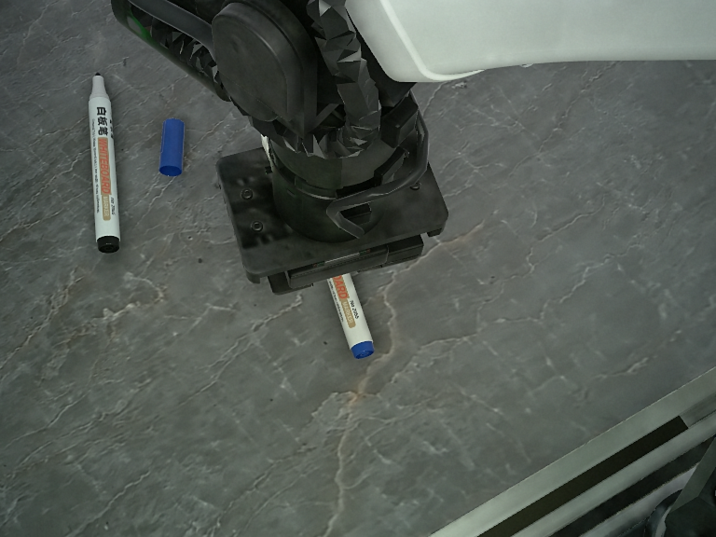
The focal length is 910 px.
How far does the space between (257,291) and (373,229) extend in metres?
0.124

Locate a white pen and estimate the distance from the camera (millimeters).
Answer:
(351, 331), 513 millimeters

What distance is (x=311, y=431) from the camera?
1.647ft

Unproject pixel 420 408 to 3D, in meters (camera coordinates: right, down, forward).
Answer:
(0.035, 0.079, 0.510)

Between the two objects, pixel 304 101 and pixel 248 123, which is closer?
pixel 304 101

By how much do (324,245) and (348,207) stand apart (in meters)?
0.072

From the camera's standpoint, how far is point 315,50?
28.4 cm

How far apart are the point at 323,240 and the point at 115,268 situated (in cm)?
16.7

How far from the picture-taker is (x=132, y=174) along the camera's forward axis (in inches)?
22.14

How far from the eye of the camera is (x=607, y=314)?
53.8 centimetres

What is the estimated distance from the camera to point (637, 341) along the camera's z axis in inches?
20.94

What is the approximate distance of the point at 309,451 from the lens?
0.497m

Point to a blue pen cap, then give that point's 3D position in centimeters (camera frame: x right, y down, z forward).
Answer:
[172,158], at (-11.3, -6.7, 55.3)

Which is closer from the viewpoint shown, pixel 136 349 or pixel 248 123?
pixel 136 349

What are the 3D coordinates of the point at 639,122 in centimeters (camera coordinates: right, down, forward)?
(18.4, -9.6, 59.5)

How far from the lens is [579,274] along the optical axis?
21.58 inches

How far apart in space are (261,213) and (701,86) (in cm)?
34.0

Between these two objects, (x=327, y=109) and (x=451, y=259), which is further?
(x=451, y=259)

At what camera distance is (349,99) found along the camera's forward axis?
0.849ft
